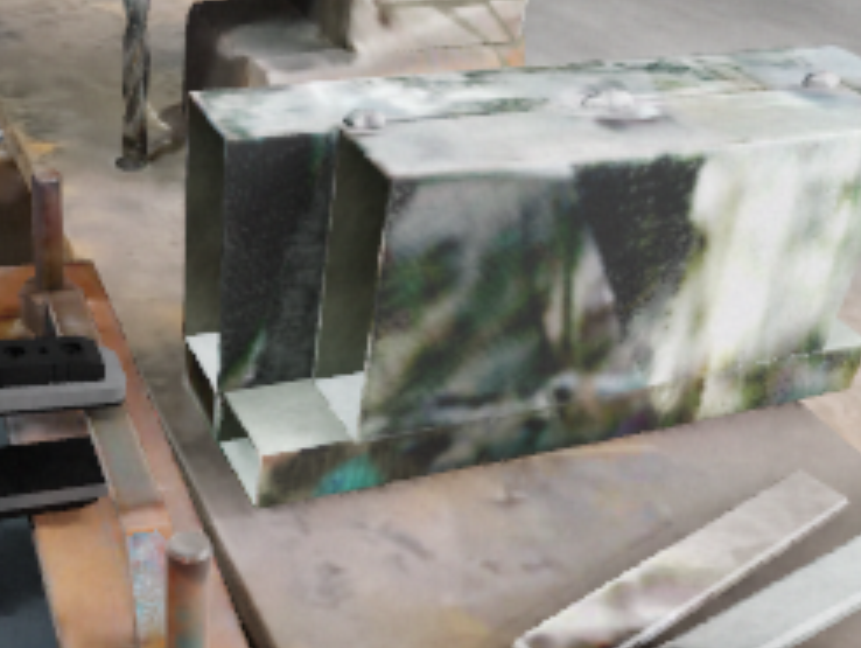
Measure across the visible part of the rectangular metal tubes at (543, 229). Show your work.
Actual size ≈ 13.4 cm
Opposite edges: (531, 67), (561, 448)
Size in the image = √((561 - 531)² + (448 - 67)²) = 382 px
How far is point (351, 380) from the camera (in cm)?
44.3
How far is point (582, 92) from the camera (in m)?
0.433
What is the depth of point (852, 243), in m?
0.458
